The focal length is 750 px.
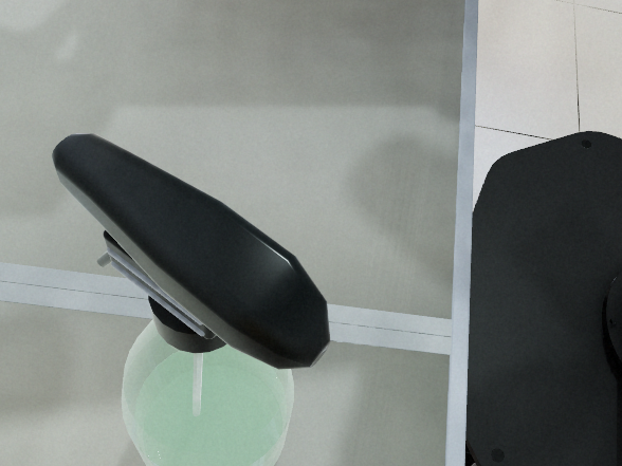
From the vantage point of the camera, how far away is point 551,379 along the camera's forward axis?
2.365ft

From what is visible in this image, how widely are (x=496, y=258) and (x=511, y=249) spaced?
0.021 metres

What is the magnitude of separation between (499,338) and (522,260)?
0.099m

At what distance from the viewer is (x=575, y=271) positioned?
2.585 ft

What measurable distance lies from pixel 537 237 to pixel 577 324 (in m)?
0.109

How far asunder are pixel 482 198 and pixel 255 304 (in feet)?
2.140

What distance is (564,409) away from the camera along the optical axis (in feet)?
2.315

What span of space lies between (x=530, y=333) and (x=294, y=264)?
1.902 feet

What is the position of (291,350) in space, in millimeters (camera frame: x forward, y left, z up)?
(215, 5, -33)

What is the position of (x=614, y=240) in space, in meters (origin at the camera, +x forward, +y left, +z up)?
(0.812, -0.339, -0.008)

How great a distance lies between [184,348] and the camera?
10.30 inches

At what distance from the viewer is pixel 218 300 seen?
21.3 centimetres

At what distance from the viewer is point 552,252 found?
0.798 meters

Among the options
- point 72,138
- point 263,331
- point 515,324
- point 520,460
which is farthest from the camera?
point 515,324

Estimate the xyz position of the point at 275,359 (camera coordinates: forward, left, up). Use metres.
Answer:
(0.219, 0.010, -0.037)

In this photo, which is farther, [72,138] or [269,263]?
[72,138]

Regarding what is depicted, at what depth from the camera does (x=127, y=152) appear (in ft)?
0.777

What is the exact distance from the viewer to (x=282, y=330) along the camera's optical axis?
213mm

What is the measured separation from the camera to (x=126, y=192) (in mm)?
228

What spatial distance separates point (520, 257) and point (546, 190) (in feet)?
0.326

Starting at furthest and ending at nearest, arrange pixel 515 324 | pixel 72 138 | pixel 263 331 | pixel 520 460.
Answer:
pixel 515 324
pixel 520 460
pixel 72 138
pixel 263 331

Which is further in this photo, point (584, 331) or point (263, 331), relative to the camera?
point (584, 331)

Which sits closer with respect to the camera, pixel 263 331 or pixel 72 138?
pixel 263 331
